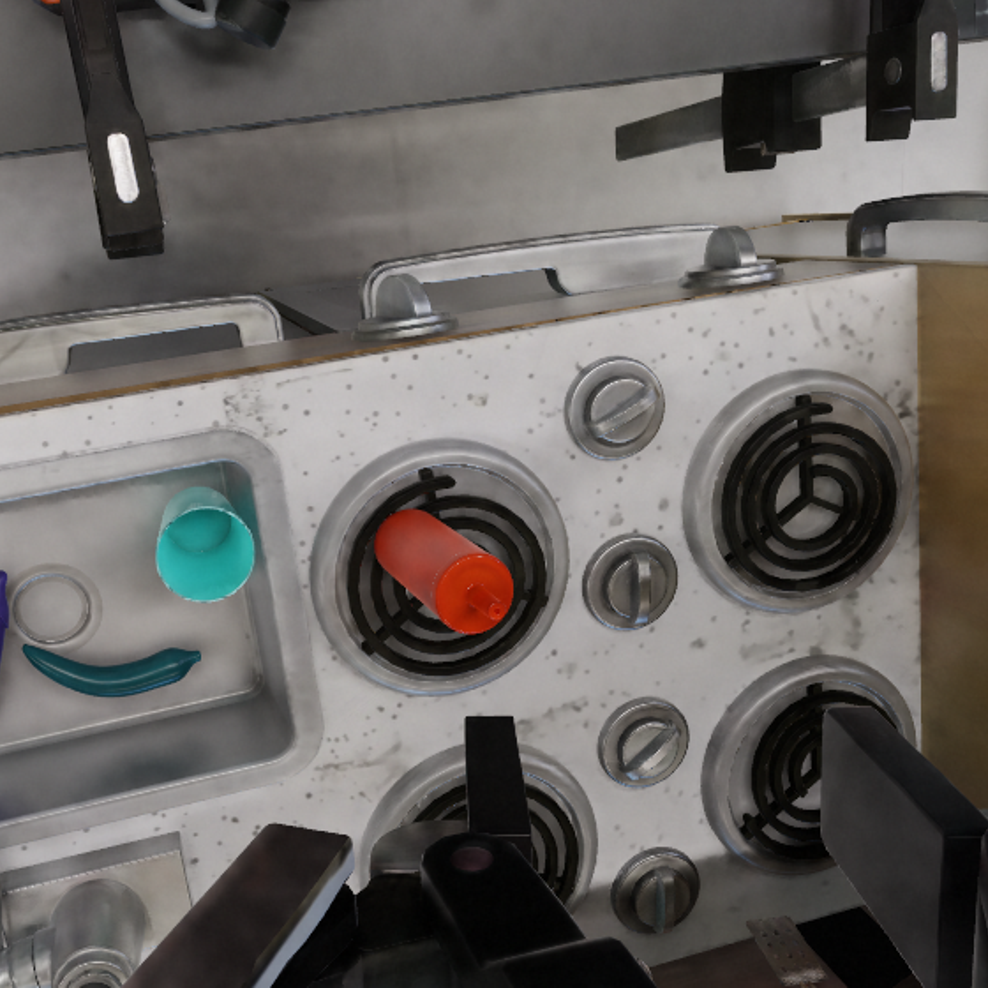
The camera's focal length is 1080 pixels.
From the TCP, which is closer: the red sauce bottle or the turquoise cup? red sauce bottle
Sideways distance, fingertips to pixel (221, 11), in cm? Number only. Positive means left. +9.5
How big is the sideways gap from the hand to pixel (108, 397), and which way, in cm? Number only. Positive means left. +18.4
